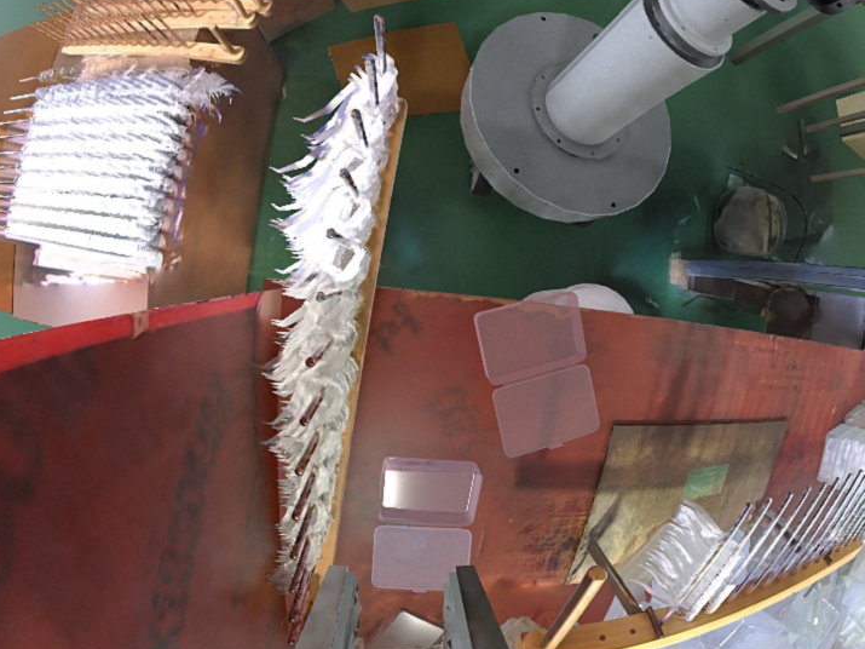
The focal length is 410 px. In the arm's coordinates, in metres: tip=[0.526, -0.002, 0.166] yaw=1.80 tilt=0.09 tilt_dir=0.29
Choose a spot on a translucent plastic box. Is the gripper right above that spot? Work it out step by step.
Translucent plastic box: at (529, 354)
Spot straight below the gripper: (399, 364)
Gap right in the image ~ 0.110 m
Gap up in the image ~ 0.007 m
Image right, in the arm's axes = (cos(yaw), sin(yaw)) = (cos(1.80), sin(1.80)) = (-0.227, 0.974)
Image up, in the arm's axes = (-sin(yaw), cos(yaw)) = (-0.974, -0.227)
Move = gap right * image right + gap up * image up = 0.110 * (-0.227, 0.974) + 0.007 * (-0.974, -0.227) = (-0.032, 0.106) m
Goal = tip + move = (0.526, -0.002) + (-0.032, 0.106) = (0.494, 0.104) m
Distance to move = sqrt((-0.032)**2 + 0.106**2) = 0.111 m
Lined up (within 0.02 m)? 0.111 >= 0.02, so no
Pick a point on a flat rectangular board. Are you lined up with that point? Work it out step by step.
Flat rectangular board: at (636, 492)
Spot straight below the gripper: (399, 364)
Gap right in the image ~ 0.246 m
Gap up in the image ~ -0.142 m
Image right, in the arm's axes = (cos(yaw), sin(yaw)) = (cos(1.80), sin(1.80)) = (-0.227, 0.974)
Image up, in the arm's axes = (-sin(yaw), cos(yaw)) = (-0.974, -0.227)
Move = gap right * image right + gap up * image up = 0.246 * (-0.227, 0.974) + (-0.142) * (-0.974, -0.227) = (0.082, 0.272) m
Goal = tip + move = (0.526, -0.002) + (0.082, 0.272) = (0.608, 0.270) m
Distance to move = sqrt(0.082**2 + 0.272**2) = 0.284 m
Lined up (within 0.02 m)? 0.284 >= 0.02, so no
